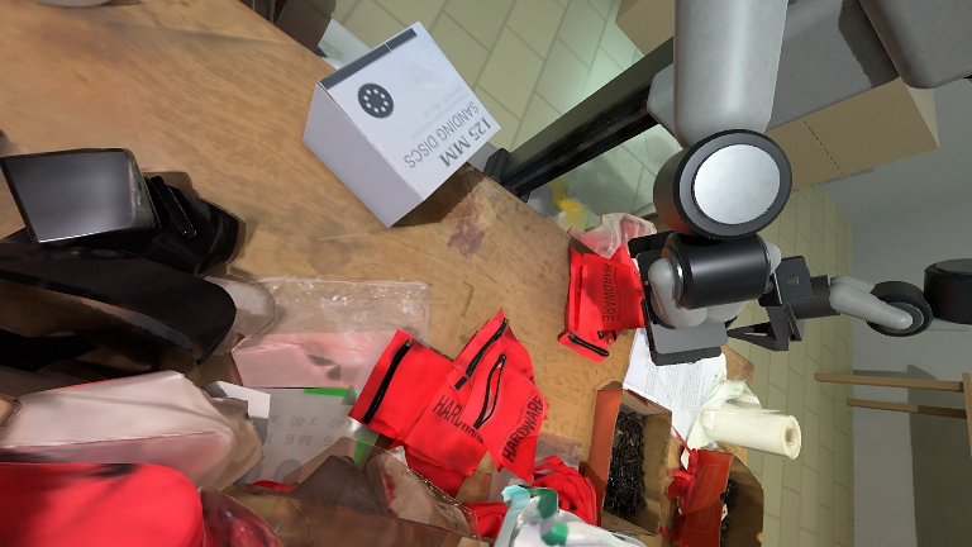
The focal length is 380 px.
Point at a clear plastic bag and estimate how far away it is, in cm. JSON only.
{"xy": [322, 319], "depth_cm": 46.6}
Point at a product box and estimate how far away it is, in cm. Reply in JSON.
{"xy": [404, 119], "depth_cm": 41.9}
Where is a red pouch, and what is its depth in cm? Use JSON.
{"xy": [517, 423], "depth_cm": 50.6}
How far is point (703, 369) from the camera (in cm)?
85.2
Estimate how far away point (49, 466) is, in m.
0.20
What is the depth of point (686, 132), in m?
0.24
